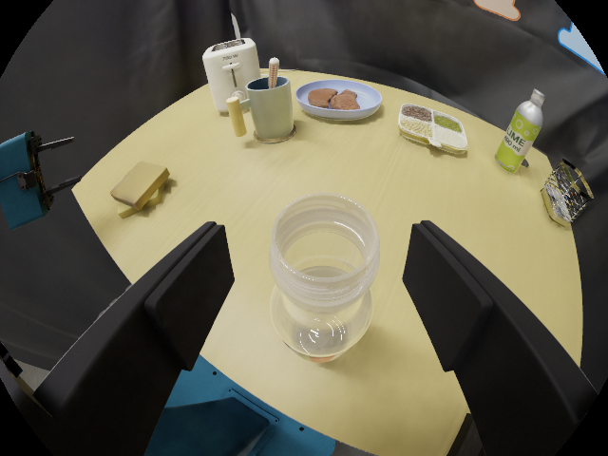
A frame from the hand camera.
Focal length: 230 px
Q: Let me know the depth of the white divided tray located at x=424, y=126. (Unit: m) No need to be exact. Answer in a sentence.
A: The depth is 0.42 m.
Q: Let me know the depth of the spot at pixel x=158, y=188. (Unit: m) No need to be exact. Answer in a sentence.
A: The depth is 0.35 m.
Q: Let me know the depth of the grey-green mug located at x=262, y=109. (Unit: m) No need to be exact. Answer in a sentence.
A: The depth is 0.37 m.
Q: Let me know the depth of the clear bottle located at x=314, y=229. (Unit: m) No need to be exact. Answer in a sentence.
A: The depth is 0.09 m.
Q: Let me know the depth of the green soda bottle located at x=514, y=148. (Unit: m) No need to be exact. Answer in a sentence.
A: The depth is 0.32 m.
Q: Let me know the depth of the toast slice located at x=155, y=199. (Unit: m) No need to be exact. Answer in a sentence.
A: The depth is 0.34 m.
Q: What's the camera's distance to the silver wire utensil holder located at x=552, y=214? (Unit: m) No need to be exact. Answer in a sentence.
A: I'd say 0.28 m.
